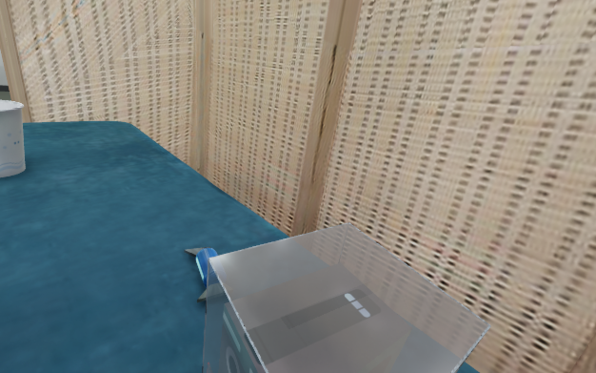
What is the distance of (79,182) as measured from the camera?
424 millimetres

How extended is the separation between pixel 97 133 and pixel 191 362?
61.4cm

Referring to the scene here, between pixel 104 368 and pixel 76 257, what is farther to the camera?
pixel 76 257

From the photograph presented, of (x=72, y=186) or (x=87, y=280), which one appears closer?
(x=87, y=280)

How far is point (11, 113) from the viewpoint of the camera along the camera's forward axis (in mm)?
394

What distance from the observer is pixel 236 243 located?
338mm

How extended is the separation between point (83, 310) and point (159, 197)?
200 millimetres

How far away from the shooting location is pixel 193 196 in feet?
1.415

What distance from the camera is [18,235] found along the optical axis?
0.994 ft

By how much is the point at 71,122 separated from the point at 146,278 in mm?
616

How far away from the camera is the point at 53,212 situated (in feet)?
1.143

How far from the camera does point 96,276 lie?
0.266m

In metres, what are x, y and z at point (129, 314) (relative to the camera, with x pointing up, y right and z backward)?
(-0.098, -0.131, -0.234)

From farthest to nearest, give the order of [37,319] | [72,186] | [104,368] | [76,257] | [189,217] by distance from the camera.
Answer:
[72,186] > [189,217] > [76,257] > [37,319] > [104,368]

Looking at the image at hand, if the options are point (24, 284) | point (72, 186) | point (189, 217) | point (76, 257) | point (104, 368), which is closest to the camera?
point (104, 368)

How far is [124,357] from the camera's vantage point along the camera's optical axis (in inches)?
7.94

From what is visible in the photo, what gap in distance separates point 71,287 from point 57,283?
0.014 metres

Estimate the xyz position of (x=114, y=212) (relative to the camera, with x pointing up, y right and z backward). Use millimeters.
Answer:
(-31, -223, -365)

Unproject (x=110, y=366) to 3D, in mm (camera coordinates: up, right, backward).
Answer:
(-115, -121, -195)

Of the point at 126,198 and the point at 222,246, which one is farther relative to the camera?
the point at 126,198

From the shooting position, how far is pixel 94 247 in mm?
301

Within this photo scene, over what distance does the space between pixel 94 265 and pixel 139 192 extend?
0.161 metres

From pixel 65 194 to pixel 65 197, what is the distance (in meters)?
0.012
